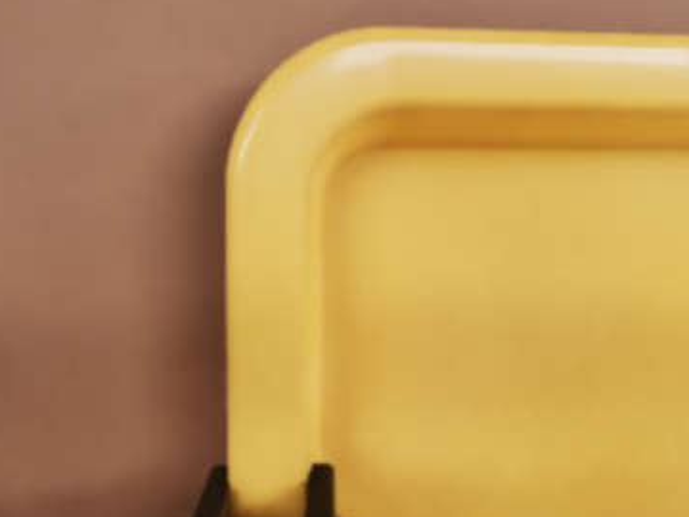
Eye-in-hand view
Query: camera to pixel x=236, y=249 distance pls
(in metres) Format: JSON
Result: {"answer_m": 0.140}
Query: Along the viewing direction, how far away is pixel x=230, y=355? (in metres) Format: JSON
Result: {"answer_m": 0.144}
Query: I need to know: is pixel x=224, y=472 over 0.1 m from the camera? Format: JSON
Result: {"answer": true}
Query: In this picture, how far from the camera is pixel x=163, y=125? (in metres) Format: JSON
Result: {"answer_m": 0.166}
Query: Depth to pixel x=485, y=360, please. (in metres) Format: JSON
Result: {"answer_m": 0.186}
Query: Estimate the real-world distance between pixel x=224, y=472 and pixel x=467, y=406. (in metres) Format: JSON
Result: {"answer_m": 0.071}
Query: How far away from the viewer does pixel x=96, y=198 sit? (in metres) Format: JSON
Result: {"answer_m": 0.165}
Query: How long would a straight line from pixel x=96, y=198 to pixel x=163, y=125 be? (in metres) Format: JSON
Result: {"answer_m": 0.026}
